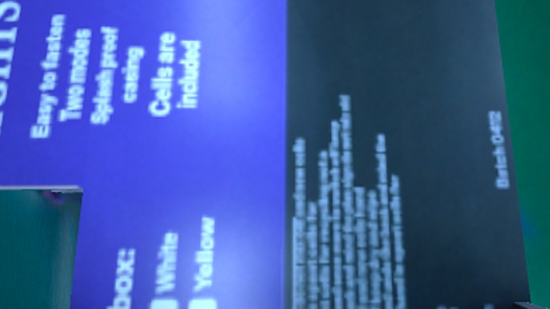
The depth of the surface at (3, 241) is 0.193 m.
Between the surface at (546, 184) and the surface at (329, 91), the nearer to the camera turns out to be the surface at (329, 91).
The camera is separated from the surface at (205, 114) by 0.079 m.
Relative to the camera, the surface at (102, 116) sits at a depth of 0.080 m.
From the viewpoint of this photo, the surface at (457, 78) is 0.078 m away.
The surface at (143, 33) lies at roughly 0.082 m from the camera.
